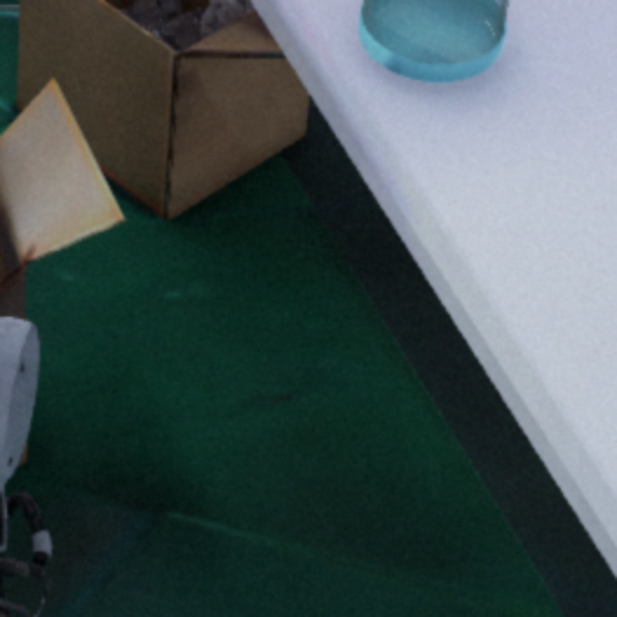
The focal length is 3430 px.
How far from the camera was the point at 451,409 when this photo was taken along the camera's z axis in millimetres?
2128

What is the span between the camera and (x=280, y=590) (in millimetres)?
2009

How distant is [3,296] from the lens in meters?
1.962

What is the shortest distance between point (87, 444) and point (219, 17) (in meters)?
0.328

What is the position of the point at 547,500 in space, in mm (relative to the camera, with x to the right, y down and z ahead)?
(145, 116, 2078)

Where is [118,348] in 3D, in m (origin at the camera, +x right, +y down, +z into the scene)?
(-0.118, 0.025, 2.143)

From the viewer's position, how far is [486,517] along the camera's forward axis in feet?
6.773

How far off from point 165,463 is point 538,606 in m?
0.242

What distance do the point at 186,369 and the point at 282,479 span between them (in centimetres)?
10.8

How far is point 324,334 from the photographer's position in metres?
2.167

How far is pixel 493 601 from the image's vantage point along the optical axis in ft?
6.614

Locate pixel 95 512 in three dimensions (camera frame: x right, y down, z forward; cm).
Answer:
(-12.6, 12.1, 204.1)

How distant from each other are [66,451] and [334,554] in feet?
0.579

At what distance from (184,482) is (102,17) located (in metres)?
0.314

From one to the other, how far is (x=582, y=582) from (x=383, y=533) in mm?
122

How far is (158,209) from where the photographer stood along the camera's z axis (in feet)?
7.321

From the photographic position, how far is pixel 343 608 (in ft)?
6.570

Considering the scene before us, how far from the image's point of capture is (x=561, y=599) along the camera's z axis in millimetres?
2022
